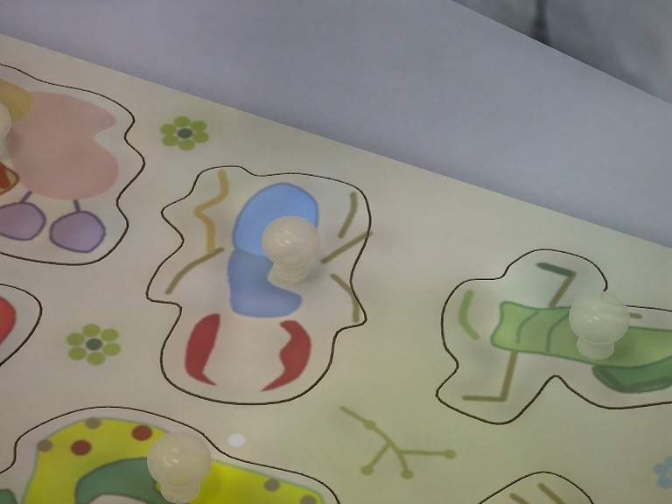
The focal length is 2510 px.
Question: For this image, determine the depth of point (106,382). Use cm. A rough figure will do.
Answer: 52 cm

Question: the depth at the wooden puzzle board at (358,444) in cm? A rough figure will do.
Answer: 51 cm

Question: Tell me which of point (266,113) and point (374,464) sits nearer to the lens.
Answer: point (374,464)

